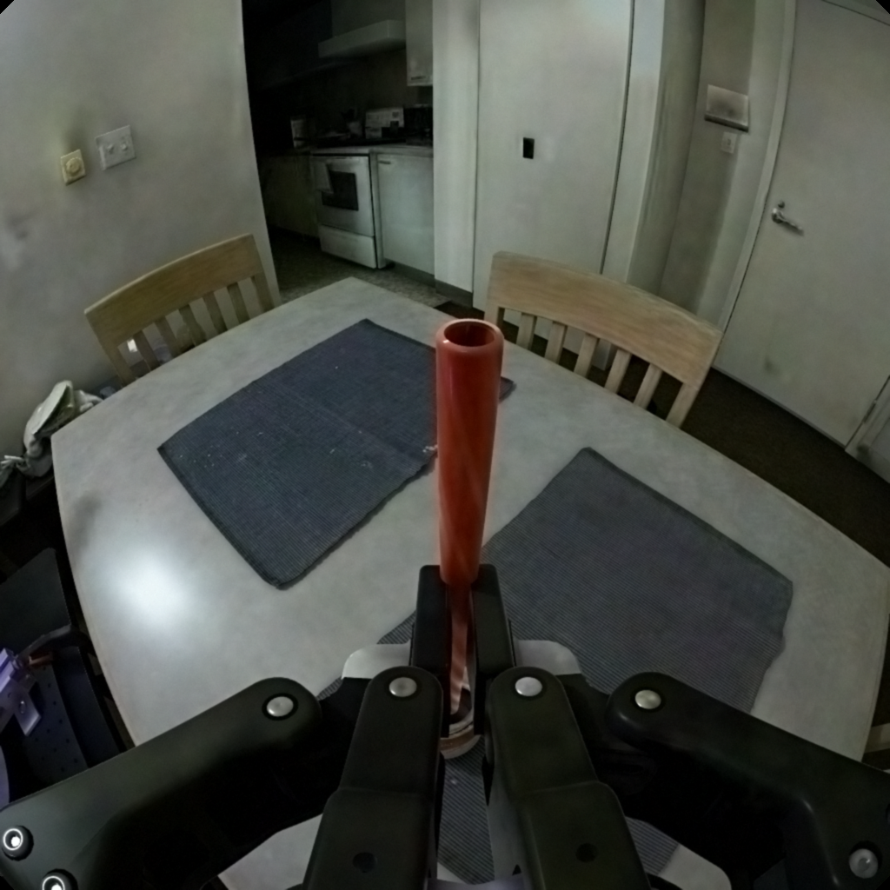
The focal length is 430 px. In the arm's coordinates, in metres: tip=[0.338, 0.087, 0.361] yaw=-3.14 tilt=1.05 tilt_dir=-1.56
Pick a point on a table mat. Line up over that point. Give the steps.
Table mat: at (304, 469)
Going straight down, the gripper lands at: (449, 728)
Error right in the picture ~ -0.177 m
Error up in the picture ~ 0.288 m
Picture right, in the arm's axes = (cos(yaw), sin(yaw)) = (cos(-3.14), sin(-3.14)) = (-1.000, -0.002)
Picture up, in the arm's axes = (-sin(yaw), cos(yaw)) = (0.002, -1.000)
Move = error right * picture right + error up * picture up = -0.177 * (-1.000, -0.002) + 0.288 * (0.002, -1.000) = (0.178, -0.288) m
Target = tip + move = (0.338, 0.087) + (0.178, -0.288) = (0.516, -0.201) m
Length of the move = sqrt(0.178**2 + (-0.288)**2) = 0.339 m
Lined up before moving (within 0.02 m)? 0.339 >= 0.02, so no
